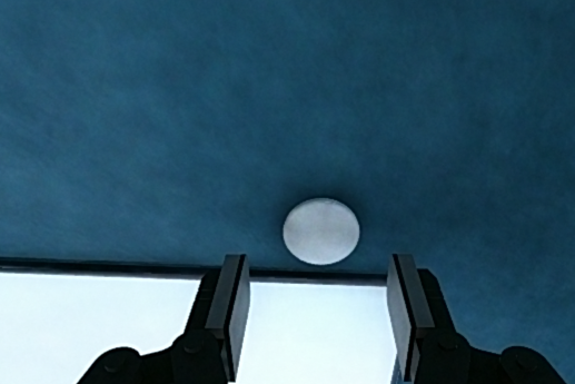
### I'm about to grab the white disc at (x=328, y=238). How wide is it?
2.9 cm.

